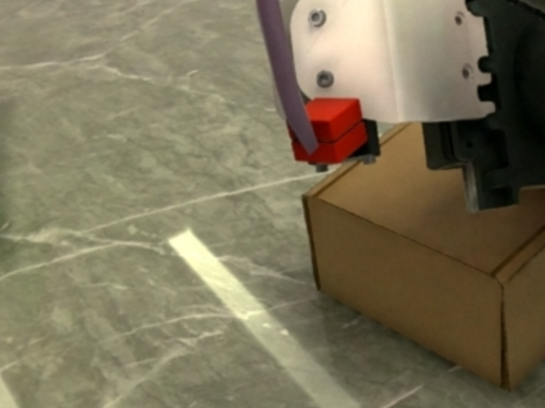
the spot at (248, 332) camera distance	0.491 m
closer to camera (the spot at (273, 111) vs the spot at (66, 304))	the spot at (66, 304)
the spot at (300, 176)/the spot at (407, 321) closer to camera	the spot at (407, 321)
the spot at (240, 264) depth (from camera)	0.534 m
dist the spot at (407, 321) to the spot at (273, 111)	0.231 m
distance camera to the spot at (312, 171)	0.592 m
